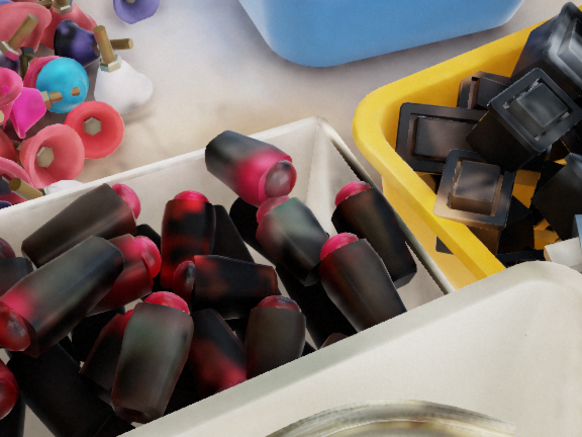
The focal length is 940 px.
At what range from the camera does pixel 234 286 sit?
271 millimetres

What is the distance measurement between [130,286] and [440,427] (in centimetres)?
10.0

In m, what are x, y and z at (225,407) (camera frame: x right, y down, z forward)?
(-0.014, 0.040, 0.200)

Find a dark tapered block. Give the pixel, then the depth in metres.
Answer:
[137, 383], 0.233 metres

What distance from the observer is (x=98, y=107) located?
345 millimetres

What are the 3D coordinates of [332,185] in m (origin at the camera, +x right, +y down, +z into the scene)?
(0.014, -0.011, 0.318)

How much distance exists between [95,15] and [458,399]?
0.242 meters

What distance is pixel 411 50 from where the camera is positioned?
1.333 feet

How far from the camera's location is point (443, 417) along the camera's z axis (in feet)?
0.669

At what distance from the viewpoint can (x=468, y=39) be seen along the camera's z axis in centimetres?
41.3

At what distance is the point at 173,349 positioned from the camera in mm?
238

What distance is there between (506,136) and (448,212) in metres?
0.030

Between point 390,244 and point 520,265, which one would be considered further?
point 390,244

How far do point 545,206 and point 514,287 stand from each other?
66mm

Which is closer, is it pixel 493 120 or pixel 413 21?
pixel 493 120

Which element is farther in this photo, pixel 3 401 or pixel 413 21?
pixel 413 21

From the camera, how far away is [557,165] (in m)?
0.324

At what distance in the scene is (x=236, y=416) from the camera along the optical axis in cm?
20.3
